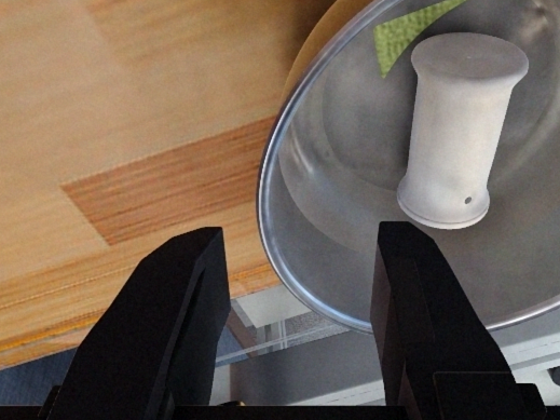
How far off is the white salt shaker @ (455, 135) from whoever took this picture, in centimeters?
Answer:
It's about 13.5 centimeters away.
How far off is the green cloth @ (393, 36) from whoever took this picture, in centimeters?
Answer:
It's about 14.4 centimeters away.
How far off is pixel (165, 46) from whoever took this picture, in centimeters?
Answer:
It's about 14.8 centimeters away.
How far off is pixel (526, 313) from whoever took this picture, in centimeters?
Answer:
It's about 15.8 centimeters away.
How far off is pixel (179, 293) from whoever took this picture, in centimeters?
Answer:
It's about 8.6 centimeters away.
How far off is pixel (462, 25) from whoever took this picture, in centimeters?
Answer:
It's about 14.4 centimeters away.
